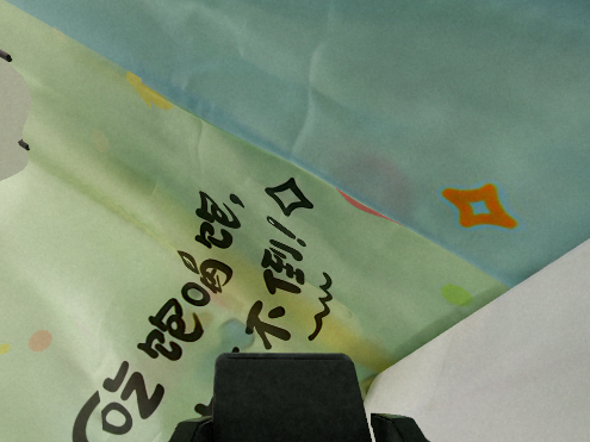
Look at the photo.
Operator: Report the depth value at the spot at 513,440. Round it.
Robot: 12 inches
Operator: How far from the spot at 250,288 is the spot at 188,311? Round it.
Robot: 6 inches
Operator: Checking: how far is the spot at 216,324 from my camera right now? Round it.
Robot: 32 inches
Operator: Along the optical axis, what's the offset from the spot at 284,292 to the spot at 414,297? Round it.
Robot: -7 inches
